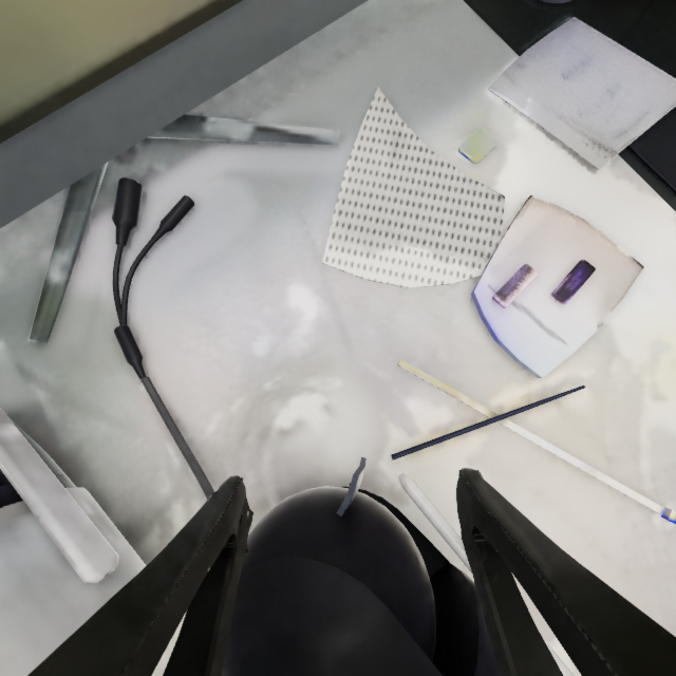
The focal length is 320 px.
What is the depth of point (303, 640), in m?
0.108
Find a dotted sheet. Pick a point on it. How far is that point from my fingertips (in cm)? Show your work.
Where the fingertips would meet: pixel (351, 487), depth ≈ 9.5 cm
Dotted sheet: pixel (385, 187), depth ≈ 26.5 cm
Ahead = object depth - fingertip depth = 26.5 - 9.5 = 17.0 cm
Right of the fingertips ≈ 3.5 cm
Down from the fingertips ≈ -17.1 cm
Straight-line distance = sqrt(ahead^2 + right^2 + down^2) = sqrt(17.0^2 + 3.5^2 + (-17.1)^2) = 24.4 cm
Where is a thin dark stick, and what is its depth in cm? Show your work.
Location: (486, 424)
Opposite edges: (391, 457), (585, 386)
Span in the image = sqrt((585 - 391)^2 + (457 - 386)^2) = 207 px
Real span ≈ 14.8 cm
Depth = focal length * real span / span in the image = 320 * 14.8 / 207 = 22.9 cm
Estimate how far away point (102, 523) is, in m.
0.185
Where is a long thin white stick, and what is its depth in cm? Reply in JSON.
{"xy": [626, 491], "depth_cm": 21.7}
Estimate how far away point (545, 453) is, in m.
0.225
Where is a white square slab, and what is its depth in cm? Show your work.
Location: (574, 89)
Opposite edges: (531, 47), (645, 130)
Span in the image = sqrt((645 - 531)^2 + (130 - 47)^2) = 141 px
Real span ≈ 12.5 cm
Depth = focal length * real span / span in the image = 320 * 12.5 / 141 = 28.4 cm
